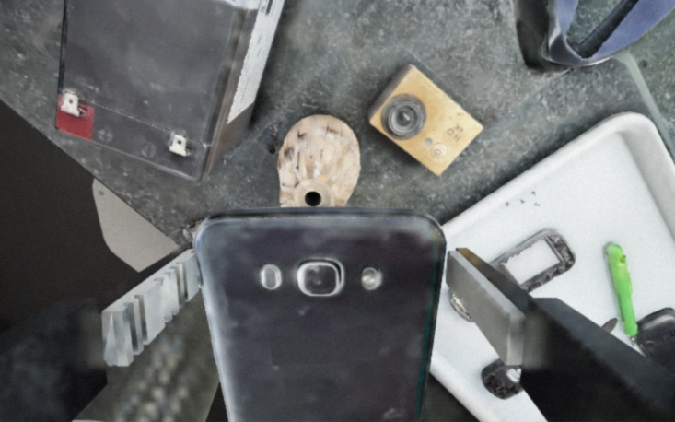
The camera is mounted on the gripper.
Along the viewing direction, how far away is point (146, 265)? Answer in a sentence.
That's 93.1 centimeters.
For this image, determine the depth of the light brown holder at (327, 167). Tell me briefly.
Roughly 19.9 centimeters.
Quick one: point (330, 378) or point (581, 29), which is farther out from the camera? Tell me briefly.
Farther: point (581, 29)
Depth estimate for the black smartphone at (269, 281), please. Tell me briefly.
Depth: 11.1 centimeters.
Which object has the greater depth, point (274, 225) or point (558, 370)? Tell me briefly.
Point (274, 225), I'd say.
